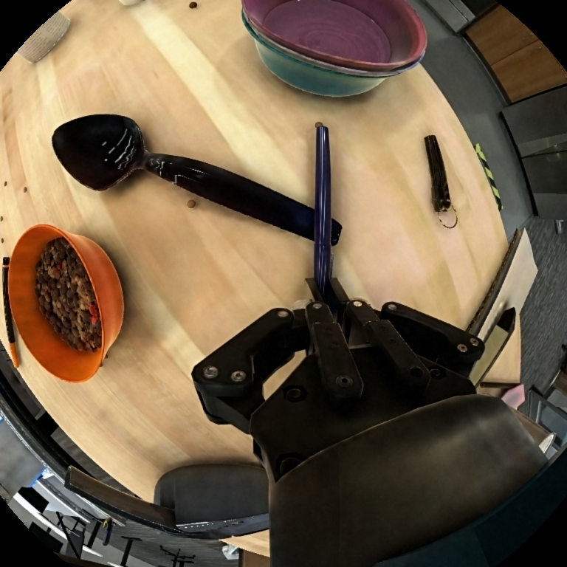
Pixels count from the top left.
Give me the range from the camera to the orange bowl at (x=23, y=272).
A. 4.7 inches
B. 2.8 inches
A. 4.7 inches
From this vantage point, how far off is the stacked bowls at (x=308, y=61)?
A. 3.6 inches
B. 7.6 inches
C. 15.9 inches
A. 3.6 inches
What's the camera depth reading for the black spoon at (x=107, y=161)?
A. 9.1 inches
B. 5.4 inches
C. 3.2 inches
B. 5.4 inches
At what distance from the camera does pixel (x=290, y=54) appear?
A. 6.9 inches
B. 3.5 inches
B. 3.5 inches
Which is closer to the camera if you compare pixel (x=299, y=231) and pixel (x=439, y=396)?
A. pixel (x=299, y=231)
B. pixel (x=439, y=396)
B. pixel (x=439, y=396)
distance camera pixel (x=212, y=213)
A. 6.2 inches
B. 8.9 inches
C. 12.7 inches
A. 6.2 inches
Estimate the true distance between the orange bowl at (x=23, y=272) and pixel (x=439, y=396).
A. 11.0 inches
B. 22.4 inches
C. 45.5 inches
A. 11.0 inches
